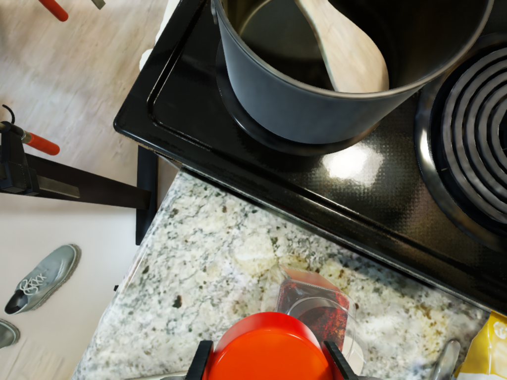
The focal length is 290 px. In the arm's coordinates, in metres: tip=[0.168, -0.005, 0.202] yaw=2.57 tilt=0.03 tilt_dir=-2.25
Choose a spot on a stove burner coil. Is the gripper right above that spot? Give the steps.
Stove burner coil: at (495, 204)
Spot straight below the gripper: (259, 283)
Gap right in the picture ≈ 0.220 m
Gap up in the picture ≈ 0.085 m
Picture right, in the arm's axes = (cos(yaw), sin(yaw)) = (cos(2.57), sin(2.57)) = (-0.841, 0.541)
Picture up, in the arm's axes = (-sin(yaw), cos(yaw)) = (-0.541, -0.841)
Move = gap right * picture right + gap up * picture up = 0.220 * (-0.841, 0.541) + 0.085 * (-0.541, -0.841) = (-0.231, 0.048) m
New position = tip + move = (0.168, -0.005) + (-0.231, 0.048) = (-0.063, 0.043) m
Length of the move = sqrt((-0.231)^2 + 0.048^2) = 0.236 m
Lined up (within 0.02 m)? 0.236 >= 0.02, so no
